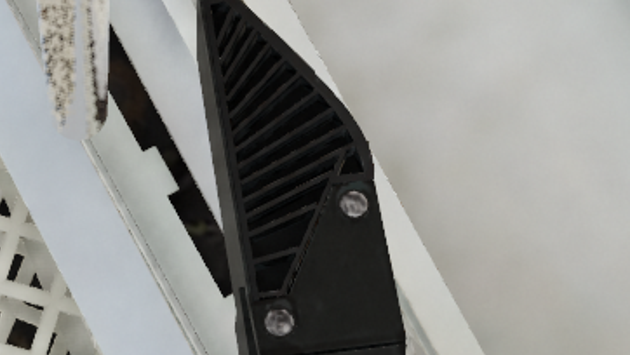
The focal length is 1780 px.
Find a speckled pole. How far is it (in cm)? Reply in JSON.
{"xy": [73, 11], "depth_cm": 36.4}
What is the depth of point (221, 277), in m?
0.559
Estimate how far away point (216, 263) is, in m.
0.560
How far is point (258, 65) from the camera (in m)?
0.311
